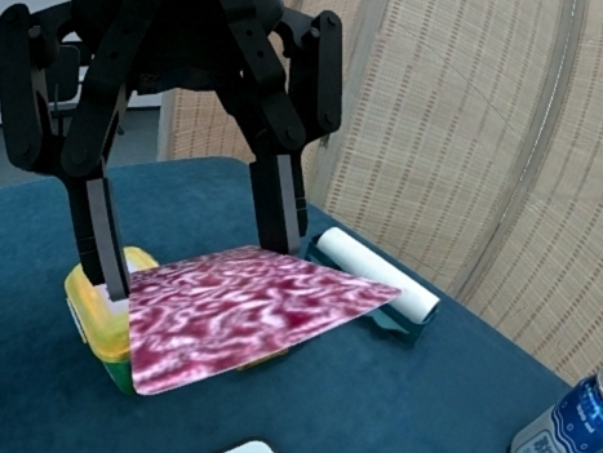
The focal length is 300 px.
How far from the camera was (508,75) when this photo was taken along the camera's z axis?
0.476m

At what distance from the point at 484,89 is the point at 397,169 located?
269 millimetres

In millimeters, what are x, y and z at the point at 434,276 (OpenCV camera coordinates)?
(350, 130, 722)

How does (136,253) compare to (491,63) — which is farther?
(491,63)

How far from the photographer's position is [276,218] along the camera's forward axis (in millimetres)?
106

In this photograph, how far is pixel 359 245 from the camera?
345 mm

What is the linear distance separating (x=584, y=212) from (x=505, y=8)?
0.449 meters

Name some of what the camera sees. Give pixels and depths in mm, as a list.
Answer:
- card (173, 306): 67 mm

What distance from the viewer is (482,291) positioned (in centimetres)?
66.5

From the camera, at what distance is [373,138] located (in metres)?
0.562

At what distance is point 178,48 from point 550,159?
0.739m

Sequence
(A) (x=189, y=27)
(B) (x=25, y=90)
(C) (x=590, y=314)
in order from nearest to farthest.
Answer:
(B) (x=25, y=90), (A) (x=189, y=27), (C) (x=590, y=314)

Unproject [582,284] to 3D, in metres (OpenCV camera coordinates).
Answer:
(0.532, 0.102, 0.375)

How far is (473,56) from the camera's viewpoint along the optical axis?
1.529 feet

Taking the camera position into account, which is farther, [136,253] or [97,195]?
[136,253]

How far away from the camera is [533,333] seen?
467mm

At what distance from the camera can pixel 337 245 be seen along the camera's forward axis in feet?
1.140

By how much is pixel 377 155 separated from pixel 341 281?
1.797 ft
